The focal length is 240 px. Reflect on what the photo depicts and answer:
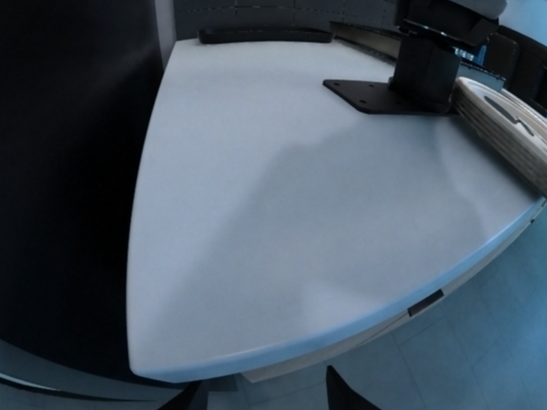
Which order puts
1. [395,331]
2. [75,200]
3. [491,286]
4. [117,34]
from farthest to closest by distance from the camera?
[491,286] > [395,331] > [117,34] > [75,200]

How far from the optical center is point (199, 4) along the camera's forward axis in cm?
41.3

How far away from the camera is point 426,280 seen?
0.229ft

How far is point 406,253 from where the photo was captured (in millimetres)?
78

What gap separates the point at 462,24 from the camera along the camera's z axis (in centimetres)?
10.7

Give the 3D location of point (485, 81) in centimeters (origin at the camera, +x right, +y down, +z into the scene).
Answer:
(33.0, -19.1, 23.8)

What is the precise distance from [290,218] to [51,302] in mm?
104

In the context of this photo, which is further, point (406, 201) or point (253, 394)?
point (253, 394)

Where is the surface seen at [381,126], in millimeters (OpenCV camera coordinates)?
(73, -53, 147)

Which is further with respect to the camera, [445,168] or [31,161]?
[445,168]

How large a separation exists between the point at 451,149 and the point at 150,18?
53.2cm

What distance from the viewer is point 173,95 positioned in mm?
175

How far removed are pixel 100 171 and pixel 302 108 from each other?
0.484ft

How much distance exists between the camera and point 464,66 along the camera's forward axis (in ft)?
0.72

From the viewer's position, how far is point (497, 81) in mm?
239

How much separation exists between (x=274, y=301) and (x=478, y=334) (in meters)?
1.33

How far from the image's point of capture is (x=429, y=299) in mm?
275
